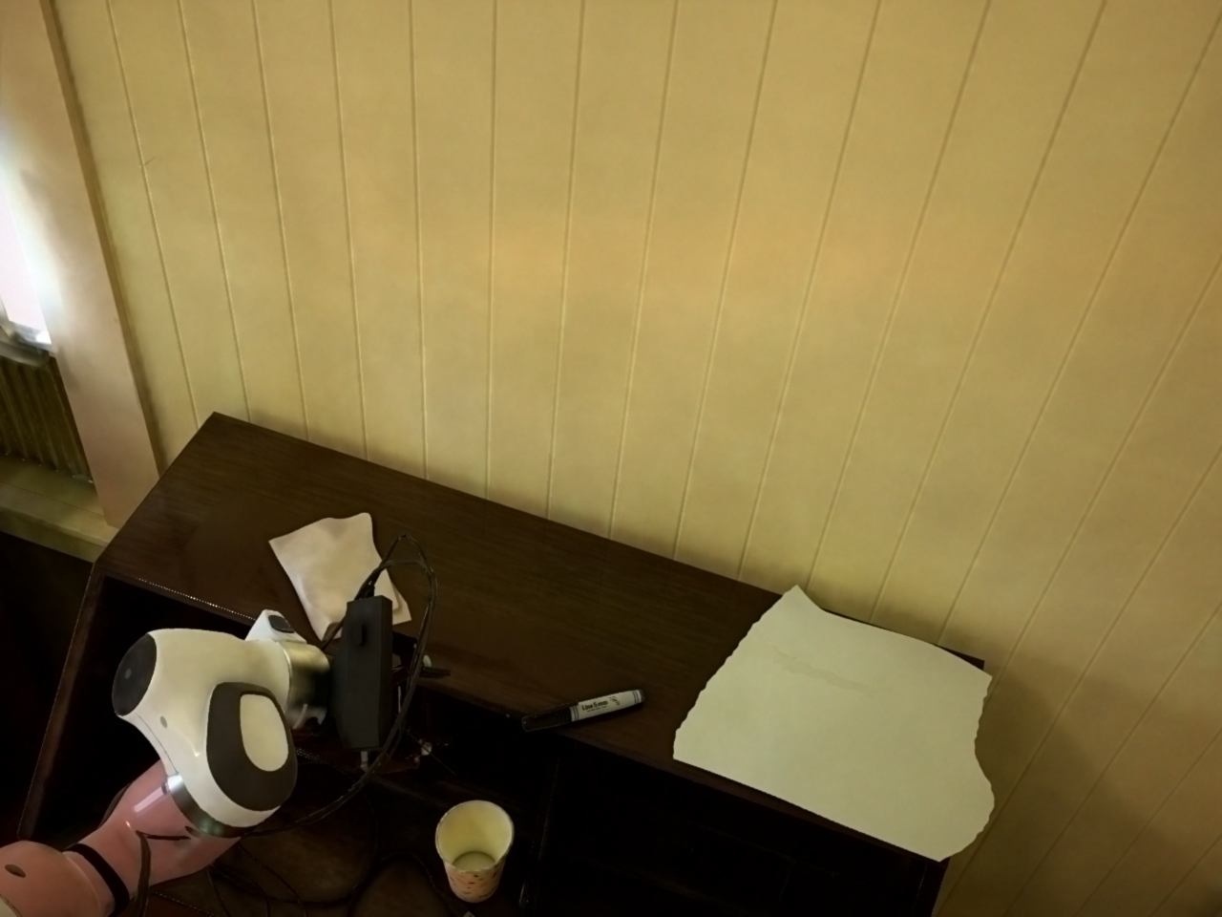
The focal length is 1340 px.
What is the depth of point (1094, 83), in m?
1.071
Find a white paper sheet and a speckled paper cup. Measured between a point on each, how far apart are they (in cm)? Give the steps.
White paper sheet: pixel (862, 758), depth: about 145.5 cm
Speckled paper cup: pixel (472, 849), depth: about 160.4 cm
Offset across the image: about 46.3 cm
Depth offset = 160.4 - 145.5 = 14.9 cm
Total distance = sqrt(offset across the image^2 + depth offset^2) = sqrt(46.3^2 + 14.9^2) = 48.6 cm
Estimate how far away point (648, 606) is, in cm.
156.9
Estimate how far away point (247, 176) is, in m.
1.445
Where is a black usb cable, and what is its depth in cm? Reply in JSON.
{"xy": [456, 907], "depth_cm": 155.8}
